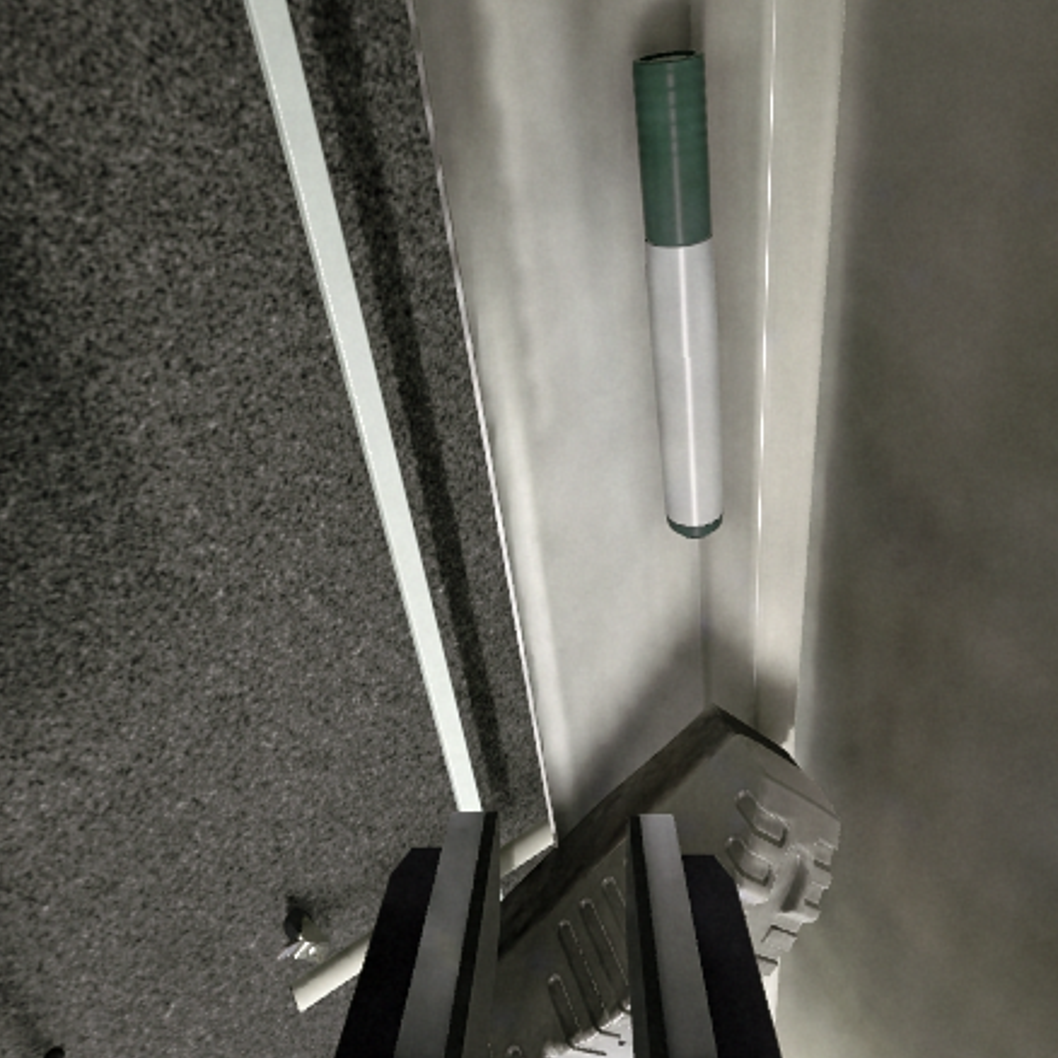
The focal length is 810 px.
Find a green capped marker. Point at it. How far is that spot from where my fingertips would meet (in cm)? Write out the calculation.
Where the fingertips would meet: at (564, 865), depth ≈ 11.5 cm
Green capped marker: at (687, 315), depth ≈ 20.7 cm
Forward = object depth − fingertip depth = 20.7 − 11.5 = 9.2 cm
Right of the fingertips ≈ 3.0 cm
Down from the fingertips ≈ -9.1 cm
Total distance = √(forward² + right² + down²) = √(9.2² + 3.0² + (-9.1)²) = 13.3 cm
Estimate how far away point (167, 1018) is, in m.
1.117
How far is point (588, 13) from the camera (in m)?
0.178
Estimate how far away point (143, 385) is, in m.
0.782
